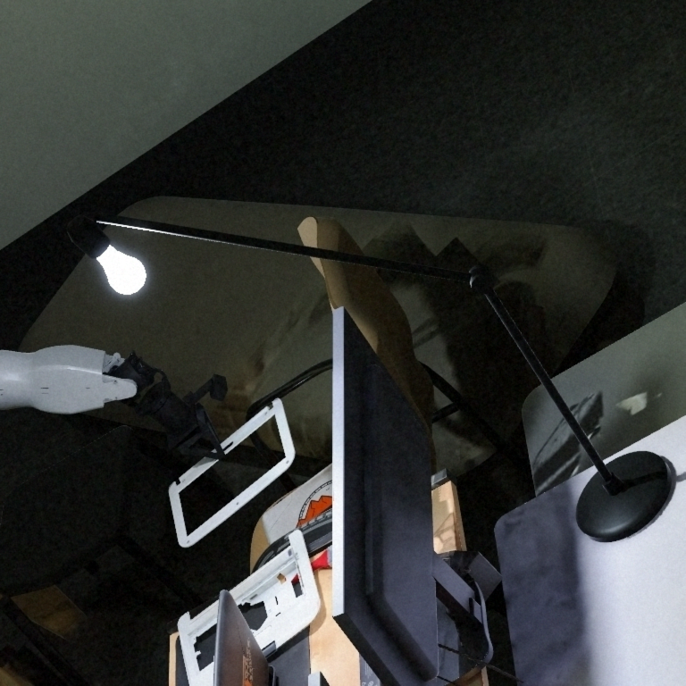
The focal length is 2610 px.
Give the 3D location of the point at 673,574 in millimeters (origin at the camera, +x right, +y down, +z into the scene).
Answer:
(467, 328, 3703)

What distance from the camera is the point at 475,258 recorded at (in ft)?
17.628

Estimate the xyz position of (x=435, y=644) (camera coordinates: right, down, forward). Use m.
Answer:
(0.129, 0.421, 3.647)

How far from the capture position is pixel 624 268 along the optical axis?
5466 mm

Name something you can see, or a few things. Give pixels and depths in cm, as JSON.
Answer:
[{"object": "white screen bezel", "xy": [194, 473], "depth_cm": 449.9}, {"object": "laptop shell", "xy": [242, 667], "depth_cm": 388.2}, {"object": "desk lamp", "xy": [621, 514], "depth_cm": 382.4}, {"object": "computer monitor", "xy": [389, 522], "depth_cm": 366.4}]

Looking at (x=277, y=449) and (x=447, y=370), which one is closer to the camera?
(x=447, y=370)

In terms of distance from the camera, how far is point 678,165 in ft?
18.341

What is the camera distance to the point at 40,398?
171.36 inches

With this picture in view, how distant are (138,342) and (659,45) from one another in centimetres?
137.4

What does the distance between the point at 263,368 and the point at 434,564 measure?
188.8 cm

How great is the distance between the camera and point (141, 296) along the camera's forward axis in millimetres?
6166

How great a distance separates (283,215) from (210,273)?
0.215 m

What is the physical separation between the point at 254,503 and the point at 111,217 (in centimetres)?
220.3

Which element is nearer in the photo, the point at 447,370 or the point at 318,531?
the point at 318,531

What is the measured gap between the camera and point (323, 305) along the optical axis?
221.66 inches

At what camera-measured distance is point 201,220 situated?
623.8cm

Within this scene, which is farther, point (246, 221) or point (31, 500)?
point (246, 221)

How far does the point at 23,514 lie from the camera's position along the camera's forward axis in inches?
223.40
